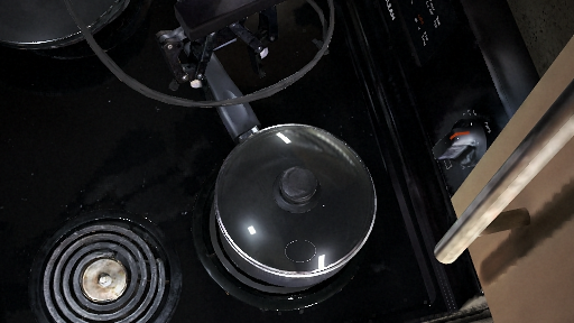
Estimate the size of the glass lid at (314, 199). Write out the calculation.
True size: about 19.1 cm
Opposite edges: (214, 199), (375, 199)
Size in the image = 375 - 214 = 161 px
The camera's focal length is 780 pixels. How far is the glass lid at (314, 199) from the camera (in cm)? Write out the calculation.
Depth = focal length * true size / size in the image = 780 * 19.1 / 161 = 92.5 cm
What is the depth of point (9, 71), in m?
1.077
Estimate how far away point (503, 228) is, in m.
0.365
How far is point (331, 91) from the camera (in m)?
1.099
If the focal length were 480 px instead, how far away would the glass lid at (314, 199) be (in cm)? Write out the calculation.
Depth = focal length * true size / size in the image = 480 * 19.1 / 161 = 56.9 cm
